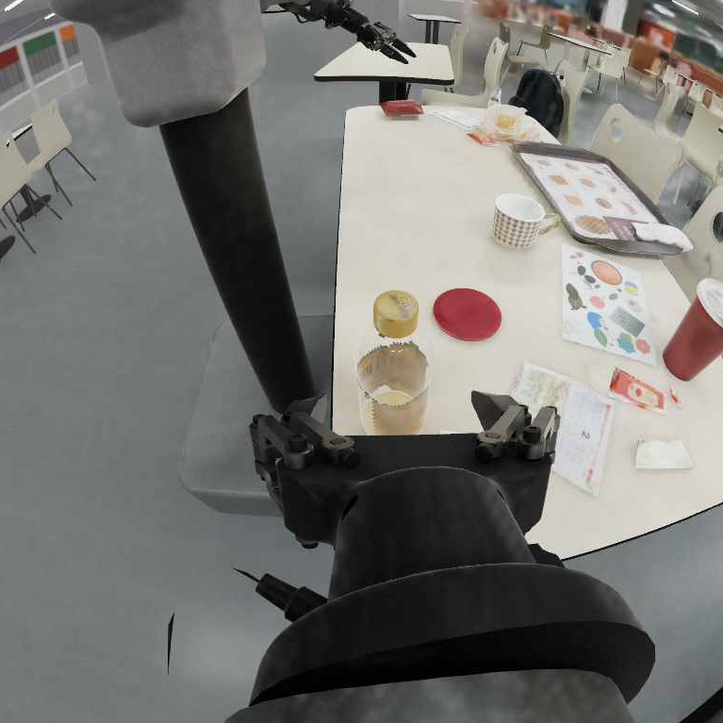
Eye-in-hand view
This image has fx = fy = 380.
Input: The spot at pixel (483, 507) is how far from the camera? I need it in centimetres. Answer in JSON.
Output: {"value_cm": 7.6}
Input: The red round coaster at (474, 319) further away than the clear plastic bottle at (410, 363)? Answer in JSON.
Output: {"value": true}
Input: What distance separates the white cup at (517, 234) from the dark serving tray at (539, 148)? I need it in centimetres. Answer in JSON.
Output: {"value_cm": 45.7}
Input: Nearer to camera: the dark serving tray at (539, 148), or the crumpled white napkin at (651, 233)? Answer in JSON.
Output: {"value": "crumpled white napkin"}
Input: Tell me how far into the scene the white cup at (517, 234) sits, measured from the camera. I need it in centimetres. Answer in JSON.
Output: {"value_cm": 51.6}
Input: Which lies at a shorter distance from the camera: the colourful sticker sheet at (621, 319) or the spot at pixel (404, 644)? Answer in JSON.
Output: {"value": "spot at pixel (404, 644)"}
